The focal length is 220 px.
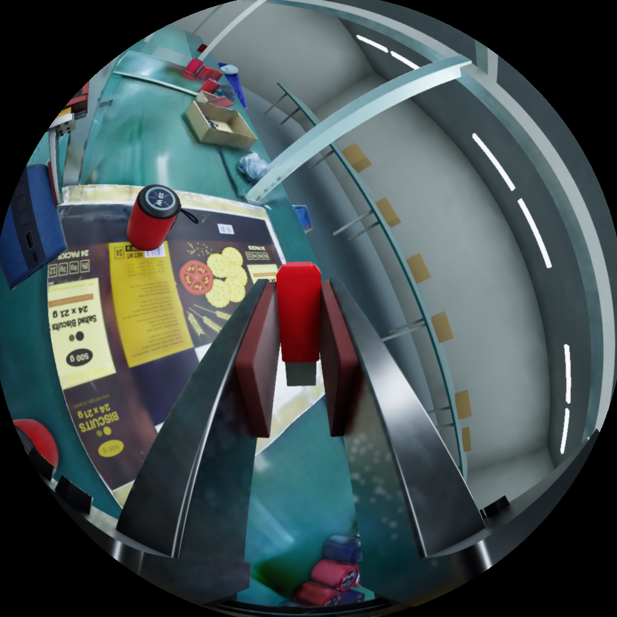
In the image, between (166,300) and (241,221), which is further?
(241,221)

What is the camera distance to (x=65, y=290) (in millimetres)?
161

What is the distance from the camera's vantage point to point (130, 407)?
194 millimetres

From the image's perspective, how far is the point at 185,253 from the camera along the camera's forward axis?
1.141 feet

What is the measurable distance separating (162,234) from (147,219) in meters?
0.045

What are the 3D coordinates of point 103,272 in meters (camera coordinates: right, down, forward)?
(-0.301, -0.054, 0.217)

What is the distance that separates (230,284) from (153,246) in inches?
6.58

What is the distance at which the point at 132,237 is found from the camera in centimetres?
25.2

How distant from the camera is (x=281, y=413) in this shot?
14.88 inches

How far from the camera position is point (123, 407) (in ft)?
0.609

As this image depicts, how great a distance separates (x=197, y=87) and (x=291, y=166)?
0.855 meters

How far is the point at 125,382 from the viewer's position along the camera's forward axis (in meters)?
0.201

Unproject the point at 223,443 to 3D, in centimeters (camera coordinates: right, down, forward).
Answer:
(-1.1, 1.8, 2.4)

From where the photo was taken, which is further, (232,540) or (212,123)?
(212,123)

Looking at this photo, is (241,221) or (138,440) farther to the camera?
(241,221)

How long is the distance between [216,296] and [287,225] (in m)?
0.429

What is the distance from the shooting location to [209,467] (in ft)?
0.060

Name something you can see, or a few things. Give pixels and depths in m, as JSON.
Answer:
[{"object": "small red usb stick", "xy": [304, 311], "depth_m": 0.070}, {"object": "open cardboard box", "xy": [229, 133], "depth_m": 0.536}, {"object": "red speaker", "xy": [143, 230], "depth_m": 0.243}]
